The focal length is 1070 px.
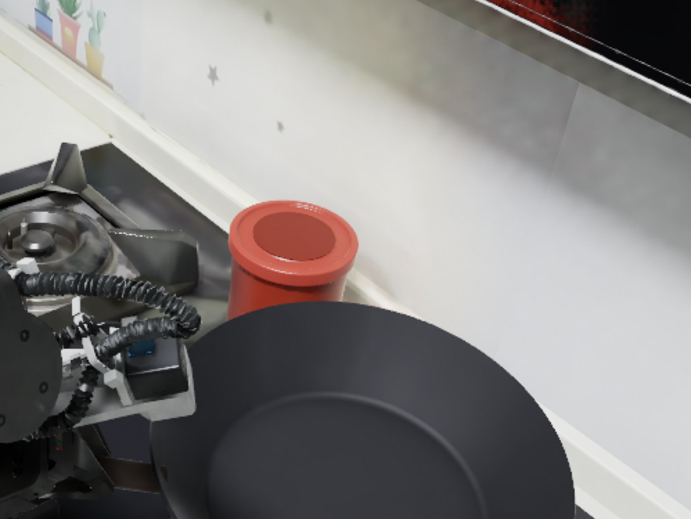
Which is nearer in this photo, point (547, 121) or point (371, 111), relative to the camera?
point (547, 121)

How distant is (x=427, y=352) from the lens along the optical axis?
0.80 m

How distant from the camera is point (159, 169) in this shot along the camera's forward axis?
1.19 metres

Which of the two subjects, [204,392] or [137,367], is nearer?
[137,367]

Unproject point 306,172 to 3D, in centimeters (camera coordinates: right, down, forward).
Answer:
(-3.7, -8.4, 103.4)

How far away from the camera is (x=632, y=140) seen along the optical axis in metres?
0.77

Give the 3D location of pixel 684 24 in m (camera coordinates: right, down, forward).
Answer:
(0.172, -0.119, 0.551)

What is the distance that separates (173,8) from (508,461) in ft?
1.98

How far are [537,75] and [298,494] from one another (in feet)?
1.16

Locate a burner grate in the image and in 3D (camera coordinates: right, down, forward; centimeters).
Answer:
(153,252), at (-17.9, -0.6, 98.9)

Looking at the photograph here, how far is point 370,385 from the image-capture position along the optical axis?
80.5cm

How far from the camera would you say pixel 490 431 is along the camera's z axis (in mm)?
772

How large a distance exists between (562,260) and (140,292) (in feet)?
1.58

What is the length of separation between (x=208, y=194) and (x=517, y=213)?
1.296 ft

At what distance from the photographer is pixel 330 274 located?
2.842ft

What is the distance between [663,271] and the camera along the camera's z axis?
2.571 feet

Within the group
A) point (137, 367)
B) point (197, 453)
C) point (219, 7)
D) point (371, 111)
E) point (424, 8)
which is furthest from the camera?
point (219, 7)

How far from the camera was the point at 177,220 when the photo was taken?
1.11 metres
